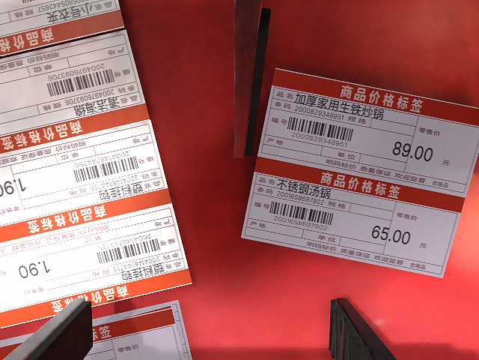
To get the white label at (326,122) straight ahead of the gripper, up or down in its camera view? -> Up
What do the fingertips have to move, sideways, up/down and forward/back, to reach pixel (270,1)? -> Right: 24 mm; up: 130 mm; forward: 20 mm
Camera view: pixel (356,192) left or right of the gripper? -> Right
